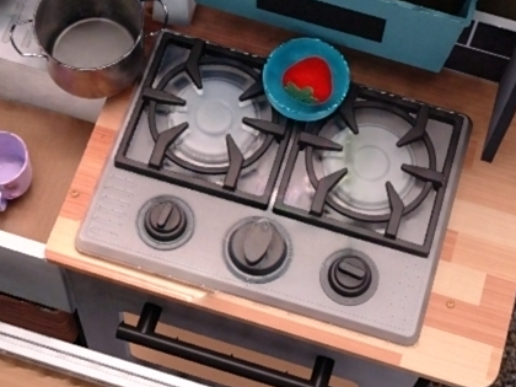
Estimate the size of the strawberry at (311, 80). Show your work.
Real size: about 4.2 cm
Opposite edges: (282, 84), (331, 78)
Size in the image = sqrt((331 - 282)^2 + (84 - 78)^2) = 49 px
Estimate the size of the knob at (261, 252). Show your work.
Real size: about 4.7 cm
Opposite edges: (237, 228), (278, 269)
Size in the image = sqrt((278 - 237)^2 + (269 - 228)^2) = 58 px
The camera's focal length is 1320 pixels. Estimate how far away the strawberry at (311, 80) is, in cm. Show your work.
Distance = focal length * real size / size in the image = 1320 * 4.2 / 49 = 113.1 cm
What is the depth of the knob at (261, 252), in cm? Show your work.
Distance = focal length * real size / size in the image = 1320 * 4.7 / 58 = 107.0 cm
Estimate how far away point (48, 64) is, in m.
1.133
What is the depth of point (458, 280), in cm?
110.9
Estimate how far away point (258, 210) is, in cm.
111.3
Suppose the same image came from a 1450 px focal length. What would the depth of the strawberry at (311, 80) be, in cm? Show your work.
Distance = focal length * real size / size in the image = 1450 * 4.2 / 49 = 124.3 cm
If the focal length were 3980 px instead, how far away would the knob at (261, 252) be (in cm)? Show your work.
Distance = focal length * real size / size in the image = 3980 * 4.7 / 58 = 322.5 cm
